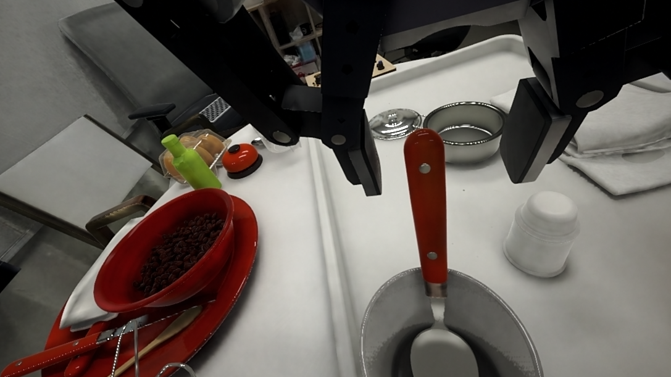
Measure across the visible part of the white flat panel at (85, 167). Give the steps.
Real span: about 45.3 cm
Edges: (45, 225), (112, 130)
Span in the image = sqrt((112 - 45)^2 + (225 - 130)^2) = 116 px
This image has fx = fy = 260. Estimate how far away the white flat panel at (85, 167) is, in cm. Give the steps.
Depth = focal length * real span / span in the image = 260 * 45.3 / 116 = 101.5 cm
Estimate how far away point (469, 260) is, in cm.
24.1
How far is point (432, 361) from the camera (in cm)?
17.5
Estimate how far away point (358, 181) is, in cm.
11.5
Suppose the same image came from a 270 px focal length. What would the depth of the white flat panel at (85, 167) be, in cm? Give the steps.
Depth = focal length * real span / span in the image = 270 * 45.3 / 116 = 105.4 cm
